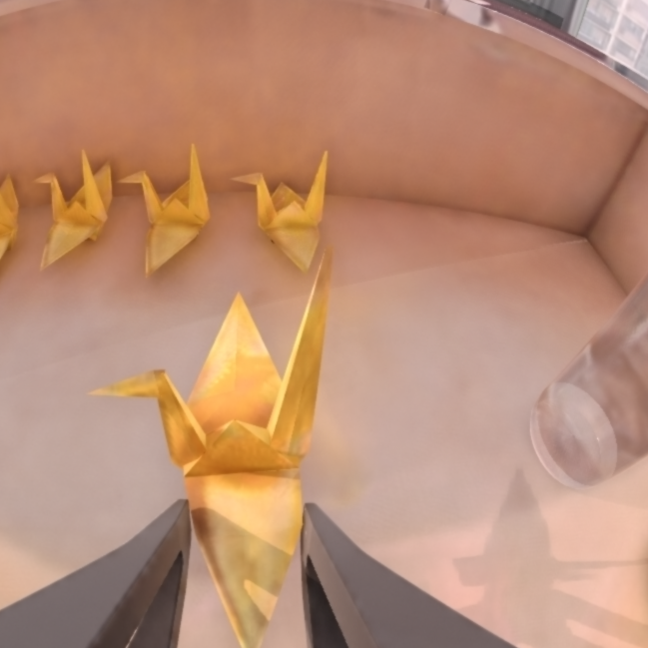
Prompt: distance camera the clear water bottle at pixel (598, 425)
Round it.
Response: The camera is 16 centimetres from the clear water bottle at pixel (598, 425).

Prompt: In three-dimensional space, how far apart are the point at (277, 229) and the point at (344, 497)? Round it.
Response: Just about 17 centimetres.

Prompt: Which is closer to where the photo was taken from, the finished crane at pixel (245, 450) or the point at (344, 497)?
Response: The nearer one is the finished crane at pixel (245, 450).

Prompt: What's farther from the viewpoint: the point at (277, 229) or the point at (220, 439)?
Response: The point at (277, 229) is more distant.

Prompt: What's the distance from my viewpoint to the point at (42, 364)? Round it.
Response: 18 centimetres from the camera.

